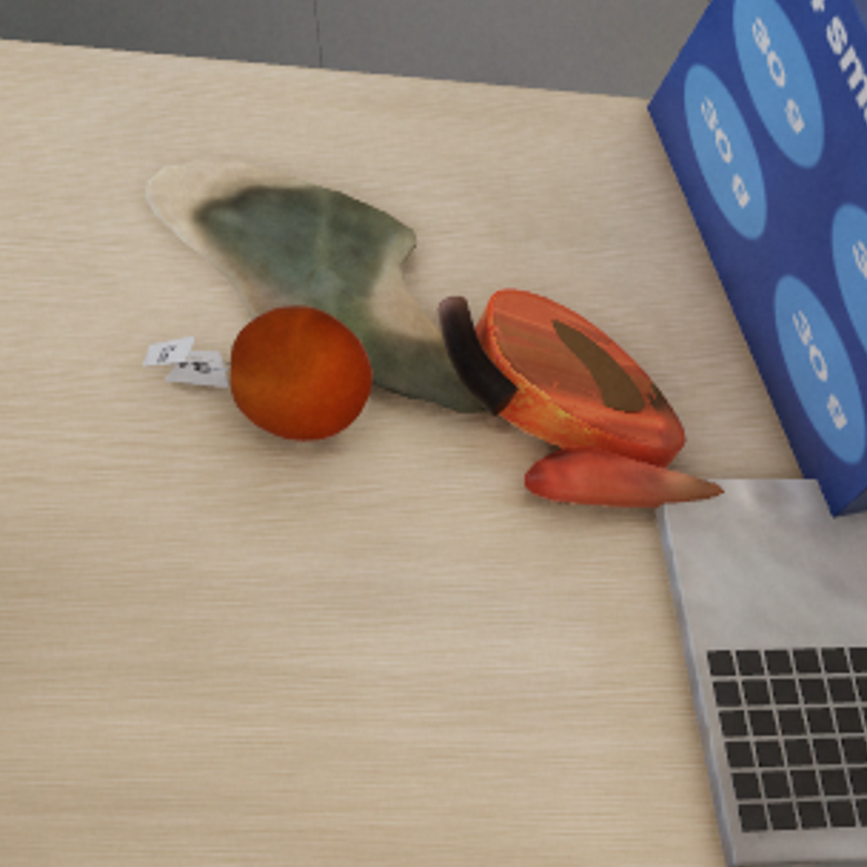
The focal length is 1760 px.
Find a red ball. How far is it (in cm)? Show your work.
Location: (303, 397)
Endpoints: (248, 322), (350, 424)
Apparent size = sqrt((350 - 248)^2 + (424 - 322)^2) = 144 px
Actual size: about 7.8 cm
Depth = focal length * actual size / apparent size = 1760 * 7.8 / 144 = 95.3 cm
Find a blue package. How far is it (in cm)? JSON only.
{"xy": [814, 212], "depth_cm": 98.4}
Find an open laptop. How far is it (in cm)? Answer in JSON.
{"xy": [822, 720], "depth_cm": 96.5}
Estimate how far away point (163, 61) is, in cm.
107.8
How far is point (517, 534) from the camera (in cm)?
99.3
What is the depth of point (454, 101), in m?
1.106
